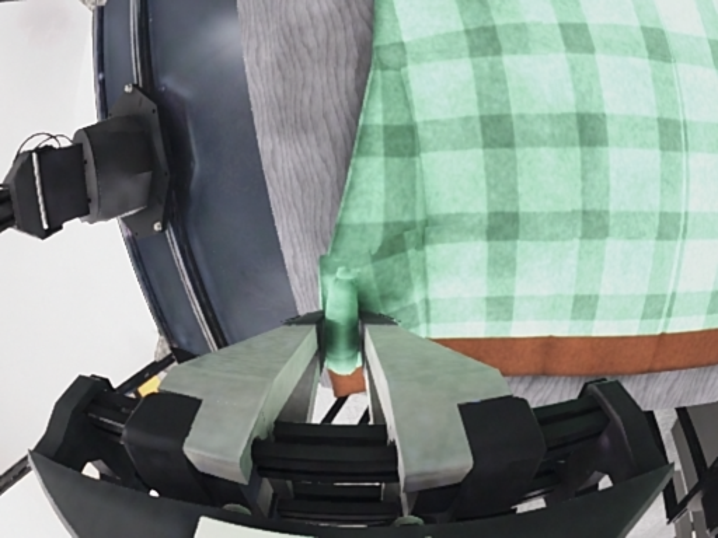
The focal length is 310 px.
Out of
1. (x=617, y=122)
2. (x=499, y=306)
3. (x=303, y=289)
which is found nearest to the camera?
(x=617, y=122)

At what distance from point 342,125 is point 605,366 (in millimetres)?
185

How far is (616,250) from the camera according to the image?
102 millimetres

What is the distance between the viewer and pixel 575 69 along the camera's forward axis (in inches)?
3.28

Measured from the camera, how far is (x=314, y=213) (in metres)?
0.166

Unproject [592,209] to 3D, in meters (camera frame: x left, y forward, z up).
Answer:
(-0.098, 0.102, 0.025)

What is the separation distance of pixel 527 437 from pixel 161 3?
51.8 cm

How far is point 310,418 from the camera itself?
94 mm

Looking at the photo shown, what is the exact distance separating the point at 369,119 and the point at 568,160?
8.5cm

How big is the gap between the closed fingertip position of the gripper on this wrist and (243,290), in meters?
0.252

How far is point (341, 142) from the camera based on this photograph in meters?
0.144

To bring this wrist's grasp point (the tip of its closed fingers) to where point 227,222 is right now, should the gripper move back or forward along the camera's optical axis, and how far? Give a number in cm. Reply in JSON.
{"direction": "forward", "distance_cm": 18.4}

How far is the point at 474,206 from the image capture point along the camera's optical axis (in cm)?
12.2

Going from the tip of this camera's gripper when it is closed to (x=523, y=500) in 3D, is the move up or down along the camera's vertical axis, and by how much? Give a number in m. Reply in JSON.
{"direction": "down", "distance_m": 0.043}

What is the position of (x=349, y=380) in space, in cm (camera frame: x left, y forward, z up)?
(0.5, 15.3, -5.8)

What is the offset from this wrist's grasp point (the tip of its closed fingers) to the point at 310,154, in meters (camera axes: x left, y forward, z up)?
(0.019, 0.019, 0.086)

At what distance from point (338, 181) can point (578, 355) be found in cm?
15.4

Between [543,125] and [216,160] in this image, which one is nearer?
[543,125]

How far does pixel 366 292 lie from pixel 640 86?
150 millimetres

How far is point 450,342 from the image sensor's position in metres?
0.149

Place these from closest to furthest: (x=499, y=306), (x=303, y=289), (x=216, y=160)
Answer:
(x=499, y=306), (x=303, y=289), (x=216, y=160)

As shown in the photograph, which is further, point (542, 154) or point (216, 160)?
point (216, 160)

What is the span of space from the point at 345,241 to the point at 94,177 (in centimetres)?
31.1

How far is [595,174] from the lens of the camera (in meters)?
0.096

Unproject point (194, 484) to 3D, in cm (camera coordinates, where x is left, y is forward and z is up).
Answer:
(3.0, 4.1, -4.0)

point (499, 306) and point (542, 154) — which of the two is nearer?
point (542, 154)

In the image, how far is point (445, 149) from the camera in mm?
119
